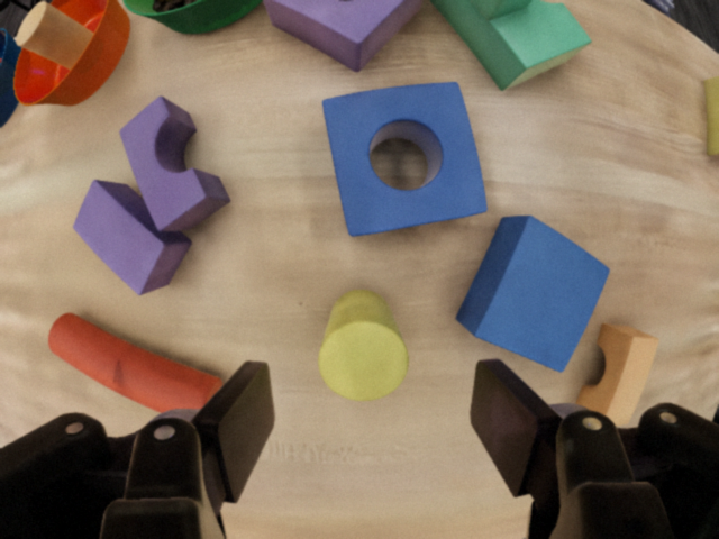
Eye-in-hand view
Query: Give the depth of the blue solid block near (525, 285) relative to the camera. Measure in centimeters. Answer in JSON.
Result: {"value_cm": 16.8}
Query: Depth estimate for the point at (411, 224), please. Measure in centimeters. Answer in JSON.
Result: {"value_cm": 16.3}
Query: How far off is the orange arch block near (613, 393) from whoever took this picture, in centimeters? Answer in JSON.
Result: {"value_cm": 17.9}
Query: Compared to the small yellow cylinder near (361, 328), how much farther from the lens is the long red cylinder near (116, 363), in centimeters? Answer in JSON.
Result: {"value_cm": 4.8}
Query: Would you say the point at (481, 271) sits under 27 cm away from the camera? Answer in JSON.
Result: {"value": true}
